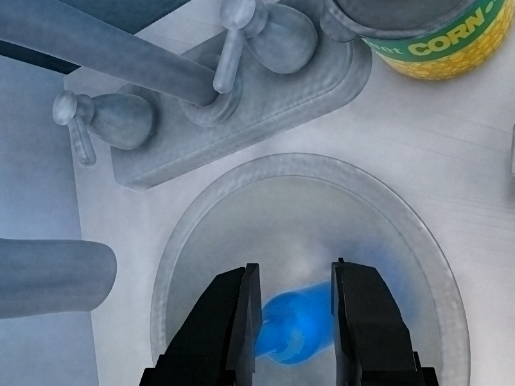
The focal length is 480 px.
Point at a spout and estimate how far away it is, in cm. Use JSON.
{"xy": [153, 64], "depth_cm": 19.2}
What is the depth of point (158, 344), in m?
0.248
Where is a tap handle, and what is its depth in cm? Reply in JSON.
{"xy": [289, 30], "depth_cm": 19.7}
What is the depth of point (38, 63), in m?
0.303
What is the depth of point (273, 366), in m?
0.269
